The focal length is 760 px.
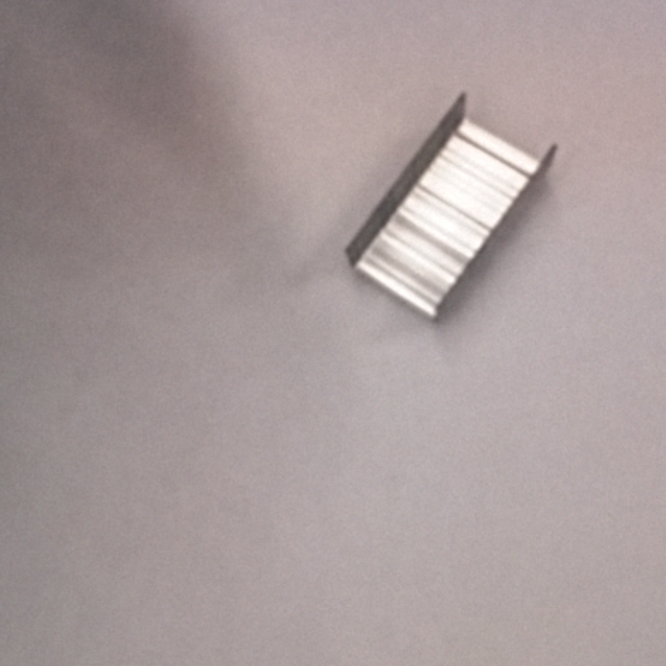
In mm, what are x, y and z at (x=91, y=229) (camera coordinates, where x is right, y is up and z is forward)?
(-32, 14, 100)

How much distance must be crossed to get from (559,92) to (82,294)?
0.065m

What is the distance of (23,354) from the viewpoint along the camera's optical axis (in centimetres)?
9.7

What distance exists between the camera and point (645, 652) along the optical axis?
0.259 ft

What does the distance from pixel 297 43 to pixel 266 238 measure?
28 millimetres

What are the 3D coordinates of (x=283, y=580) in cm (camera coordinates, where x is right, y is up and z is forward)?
(-0.6, -2.8, 8.6)

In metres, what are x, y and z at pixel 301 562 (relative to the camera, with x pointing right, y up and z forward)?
(-0.004, -0.026, 0.086)

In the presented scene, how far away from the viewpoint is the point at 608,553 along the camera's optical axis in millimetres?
82

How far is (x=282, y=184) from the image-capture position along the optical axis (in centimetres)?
9.7

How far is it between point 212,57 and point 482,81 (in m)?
0.036

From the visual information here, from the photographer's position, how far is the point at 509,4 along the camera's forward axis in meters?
0.098

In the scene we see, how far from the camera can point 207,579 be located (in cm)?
8.7

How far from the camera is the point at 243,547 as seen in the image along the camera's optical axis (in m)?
0.087

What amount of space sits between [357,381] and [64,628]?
0.044 metres

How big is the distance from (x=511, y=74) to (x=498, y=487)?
51 mm

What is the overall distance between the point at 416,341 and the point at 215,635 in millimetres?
40

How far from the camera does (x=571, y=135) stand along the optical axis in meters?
0.093

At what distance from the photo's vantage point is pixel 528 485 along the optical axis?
0.084 metres
